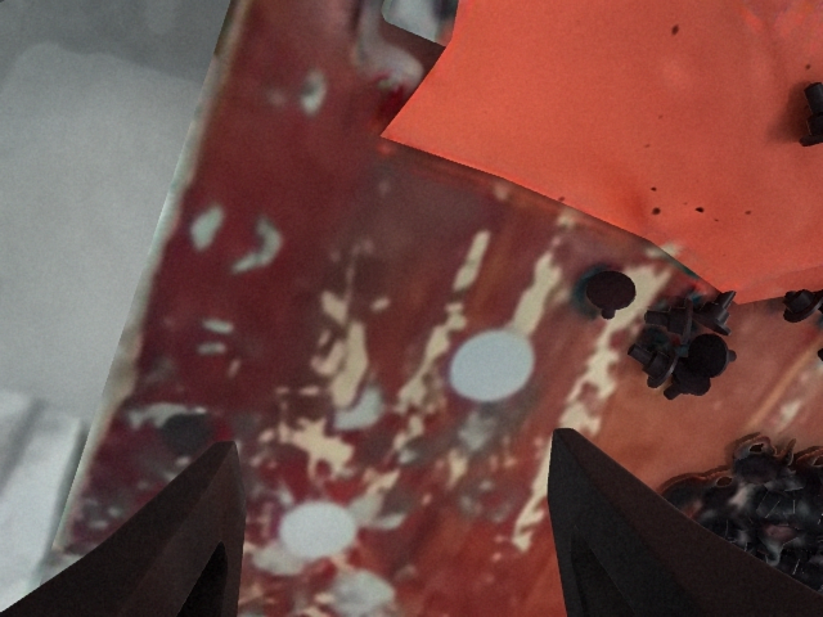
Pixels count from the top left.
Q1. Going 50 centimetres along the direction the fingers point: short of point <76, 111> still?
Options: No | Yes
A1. No

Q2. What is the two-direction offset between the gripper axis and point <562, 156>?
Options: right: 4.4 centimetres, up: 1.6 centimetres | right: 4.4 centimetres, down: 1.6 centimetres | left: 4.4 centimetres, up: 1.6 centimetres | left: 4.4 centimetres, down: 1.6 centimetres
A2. right: 4.4 centimetres, up: 1.6 centimetres

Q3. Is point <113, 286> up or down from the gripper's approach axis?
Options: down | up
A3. down

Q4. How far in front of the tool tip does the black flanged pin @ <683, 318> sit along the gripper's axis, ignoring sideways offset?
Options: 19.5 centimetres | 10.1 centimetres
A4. 10.1 centimetres

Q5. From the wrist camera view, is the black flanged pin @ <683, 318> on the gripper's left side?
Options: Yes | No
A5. No

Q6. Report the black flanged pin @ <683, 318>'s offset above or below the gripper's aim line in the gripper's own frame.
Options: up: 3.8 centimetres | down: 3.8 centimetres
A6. down: 3.8 centimetres

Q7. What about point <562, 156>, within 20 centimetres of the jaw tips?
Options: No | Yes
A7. Yes

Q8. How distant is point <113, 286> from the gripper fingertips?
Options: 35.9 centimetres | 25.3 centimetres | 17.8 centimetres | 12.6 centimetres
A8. 25.3 centimetres

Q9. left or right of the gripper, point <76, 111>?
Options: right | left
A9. left

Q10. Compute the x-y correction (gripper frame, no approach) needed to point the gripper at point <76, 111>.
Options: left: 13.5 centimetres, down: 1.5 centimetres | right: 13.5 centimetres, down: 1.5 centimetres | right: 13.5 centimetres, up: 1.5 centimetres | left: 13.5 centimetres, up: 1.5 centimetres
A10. left: 13.5 centimetres, down: 1.5 centimetres

